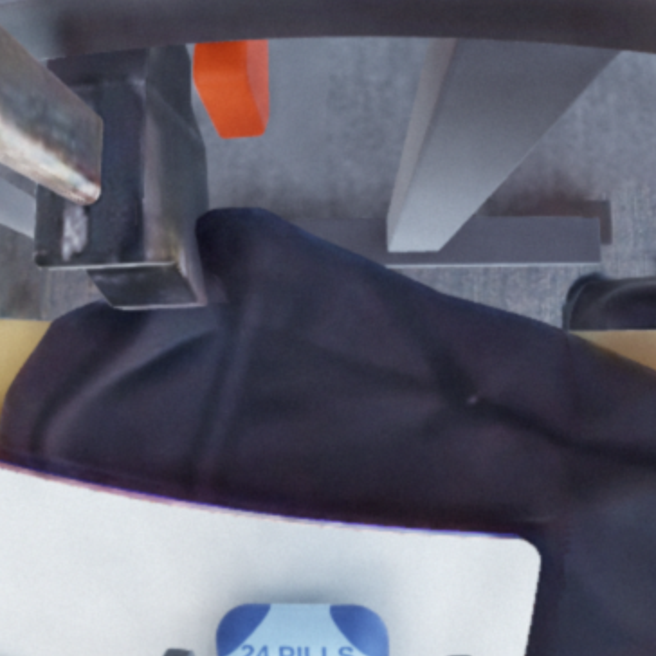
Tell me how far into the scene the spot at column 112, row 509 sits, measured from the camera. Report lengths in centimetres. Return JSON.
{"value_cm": 15.5}
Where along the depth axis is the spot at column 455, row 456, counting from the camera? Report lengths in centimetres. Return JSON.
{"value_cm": 15.5}
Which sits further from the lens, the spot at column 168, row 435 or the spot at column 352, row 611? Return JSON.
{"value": "spot at column 168, row 435"}
